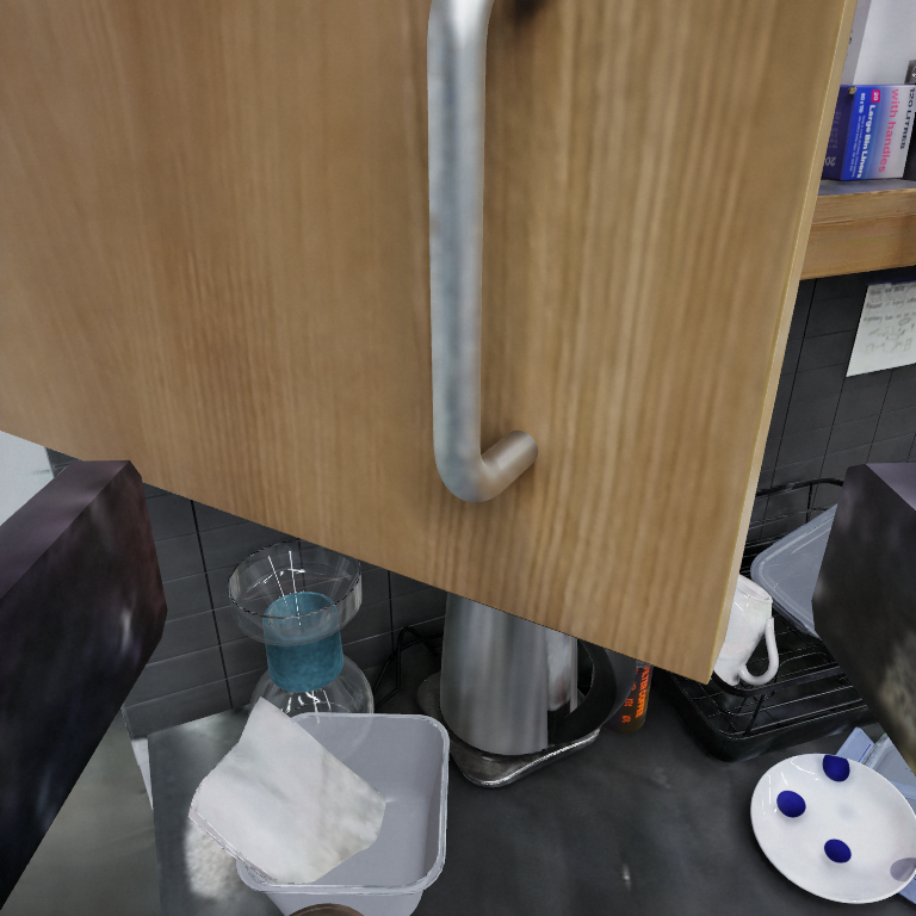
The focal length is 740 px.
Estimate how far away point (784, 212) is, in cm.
12.9
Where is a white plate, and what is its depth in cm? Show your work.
Location: (846, 830)
Opposite edges: (833, 755), (833, 900)
Size in pixels = 900 − 755 = 145 px
Physical size ≈ 13.6 cm
Depth = focal length × physical size / size in pixels = 740 × 13.6 / 145 = 69.4 cm
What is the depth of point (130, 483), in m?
0.074
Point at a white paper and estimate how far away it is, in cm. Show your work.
Location: (292, 824)
Opposite edges: (224, 757), (348, 858)
Size in pixels = √((348 − 224)² + (858 − 757)²) = 160 px
Physical size ≈ 13.7 cm
Depth = focal length × physical size / size in pixels = 740 × 13.7 / 160 = 63.4 cm
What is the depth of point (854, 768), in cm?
70.7
